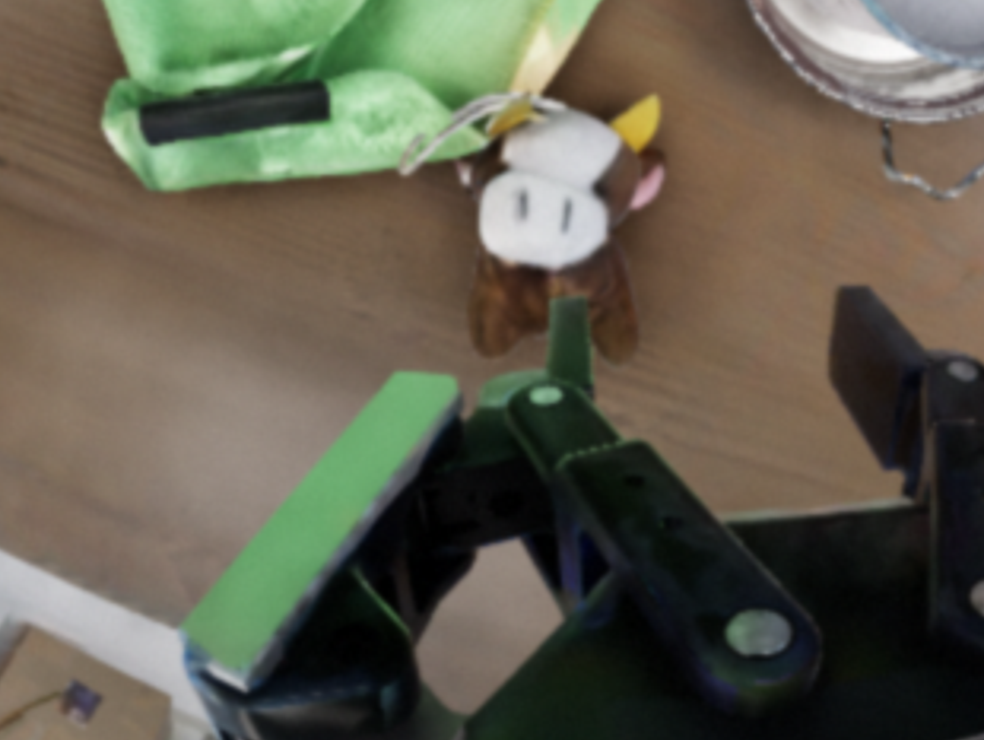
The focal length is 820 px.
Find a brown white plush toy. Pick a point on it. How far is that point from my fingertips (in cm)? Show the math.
Where the fingertips would meet: pixel (707, 329), depth ≈ 17.0 cm
Brown white plush toy: pixel (557, 157), depth ≈ 19.0 cm
Forward = object depth − fingertip depth = 19.0 − 17.0 = 2.0 cm
Right of the fingertips ≈ -3.2 cm
Down from the fingertips ≈ -3.9 cm
Straight-line distance = √(forward² + right² + down²) = √(2.0² + (-3.2)² + (-3.9)²) = 5.4 cm
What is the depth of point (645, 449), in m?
0.099
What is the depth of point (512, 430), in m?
0.119
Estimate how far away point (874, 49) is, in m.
0.206
